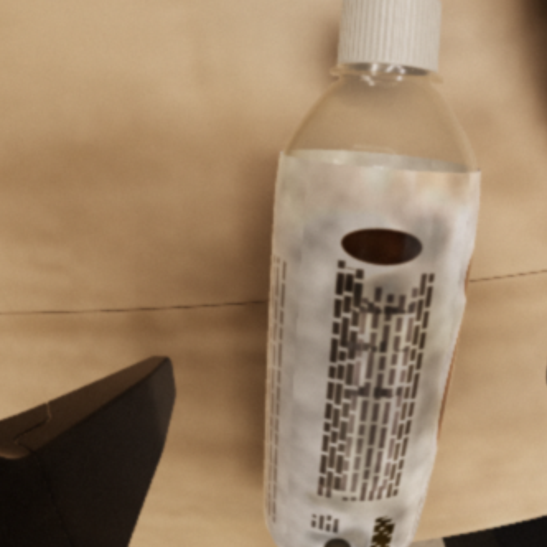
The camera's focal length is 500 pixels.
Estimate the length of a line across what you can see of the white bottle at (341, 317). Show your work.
Physical span ≈ 5.9 cm
Edge pixels: (268, 312), (461, 326)
Apparent span = √((461 − 268)² + (326 − 312)²) = 194 px
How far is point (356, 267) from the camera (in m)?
0.130
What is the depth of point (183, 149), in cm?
18.6
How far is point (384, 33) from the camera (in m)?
0.136
